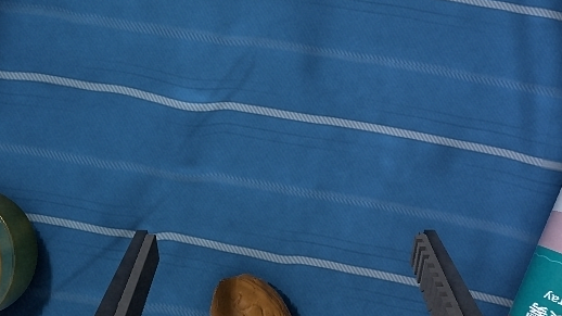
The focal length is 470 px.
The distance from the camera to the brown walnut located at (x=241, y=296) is 7.9 inches.
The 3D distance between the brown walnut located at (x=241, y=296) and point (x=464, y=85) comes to 5.7 inches.
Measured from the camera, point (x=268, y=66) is 9.0 inches away.
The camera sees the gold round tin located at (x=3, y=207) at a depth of 8.7 inches.
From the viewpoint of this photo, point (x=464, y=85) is 8.9 inches away.
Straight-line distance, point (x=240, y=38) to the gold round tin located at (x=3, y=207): 5.5 inches.
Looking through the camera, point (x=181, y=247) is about 9.0 inches away.
